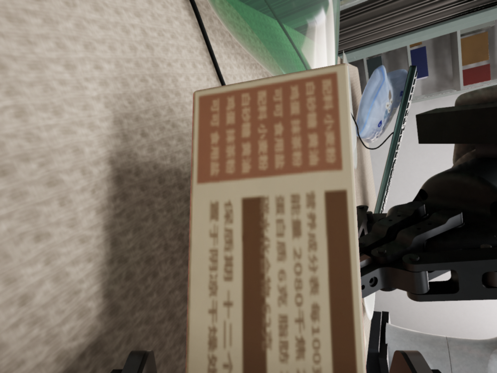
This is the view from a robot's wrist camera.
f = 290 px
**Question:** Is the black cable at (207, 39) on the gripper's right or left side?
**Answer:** Left!

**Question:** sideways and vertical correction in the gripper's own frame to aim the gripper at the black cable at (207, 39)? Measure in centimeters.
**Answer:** In gripper coordinates, pointing the fingers straight at the black cable at (207, 39) calls for a shift of 3.6 centimeters to the left and 11.9 centimeters up.

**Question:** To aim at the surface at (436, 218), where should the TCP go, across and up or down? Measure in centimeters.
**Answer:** 11.4 centimeters to the right and 1.0 centimeters up should do it.

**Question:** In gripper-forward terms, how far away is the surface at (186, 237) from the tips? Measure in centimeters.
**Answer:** 6.1 centimeters along the approach axis.

